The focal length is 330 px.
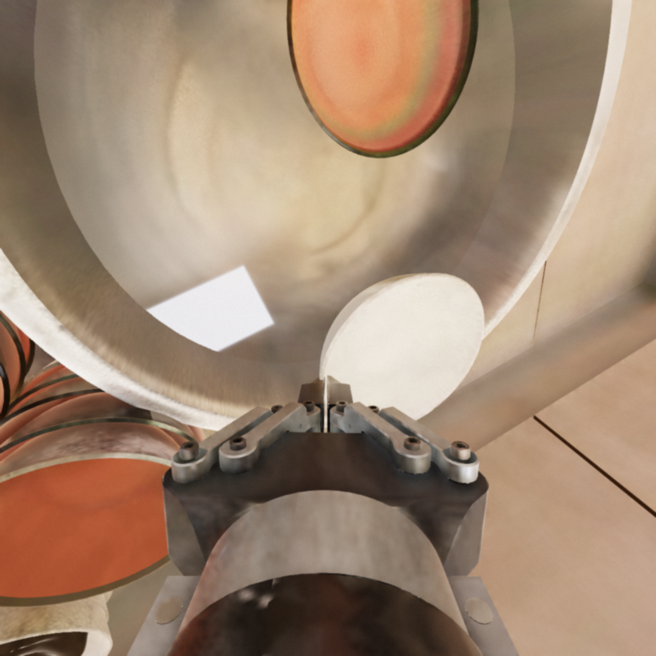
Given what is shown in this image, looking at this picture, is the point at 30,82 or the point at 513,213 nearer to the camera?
the point at 30,82

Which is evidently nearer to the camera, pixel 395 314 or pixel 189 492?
pixel 189 492

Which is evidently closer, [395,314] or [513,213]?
[395,314]

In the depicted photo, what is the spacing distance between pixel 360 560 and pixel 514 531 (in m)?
0.396

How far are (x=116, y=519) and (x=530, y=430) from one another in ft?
1.482

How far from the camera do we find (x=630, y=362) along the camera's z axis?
453 mm

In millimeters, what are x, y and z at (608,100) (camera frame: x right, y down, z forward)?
(184, -149, 213)

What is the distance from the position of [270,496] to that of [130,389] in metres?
0.138

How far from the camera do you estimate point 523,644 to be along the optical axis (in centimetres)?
28.6

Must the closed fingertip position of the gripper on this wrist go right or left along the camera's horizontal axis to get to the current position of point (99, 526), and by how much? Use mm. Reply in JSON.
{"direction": "left", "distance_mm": 152}

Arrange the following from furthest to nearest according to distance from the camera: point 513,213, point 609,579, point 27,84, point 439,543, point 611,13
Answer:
point 609,579 > point 513,213 > point 611,13 > point 27,84 > point 439,543

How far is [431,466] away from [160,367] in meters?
0.172

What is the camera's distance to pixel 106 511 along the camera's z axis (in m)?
0.223

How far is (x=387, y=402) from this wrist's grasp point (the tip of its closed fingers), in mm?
64

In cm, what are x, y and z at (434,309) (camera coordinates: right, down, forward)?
(7.5, -1.3, 22.9)

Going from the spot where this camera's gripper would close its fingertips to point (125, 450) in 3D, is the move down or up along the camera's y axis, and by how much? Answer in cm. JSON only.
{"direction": "down", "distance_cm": 2.8}

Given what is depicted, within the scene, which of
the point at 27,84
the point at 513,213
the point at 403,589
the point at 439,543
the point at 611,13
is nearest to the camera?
the point at 403,589

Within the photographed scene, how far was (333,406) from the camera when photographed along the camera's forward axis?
0.147 meters

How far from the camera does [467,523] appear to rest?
0.084 meters

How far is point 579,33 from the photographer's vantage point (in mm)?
199

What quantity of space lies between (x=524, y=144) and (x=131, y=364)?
0.320 m

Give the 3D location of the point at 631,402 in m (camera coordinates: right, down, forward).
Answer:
(0.384, 0.095, 0.413)

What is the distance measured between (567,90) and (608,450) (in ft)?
1.249

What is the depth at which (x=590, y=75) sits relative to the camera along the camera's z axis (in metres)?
0.207

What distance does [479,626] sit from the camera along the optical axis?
61 millimetres

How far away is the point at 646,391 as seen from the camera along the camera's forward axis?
1.374ft

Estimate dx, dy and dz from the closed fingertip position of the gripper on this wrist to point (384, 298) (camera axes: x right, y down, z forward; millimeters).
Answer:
(38, -52, 2)
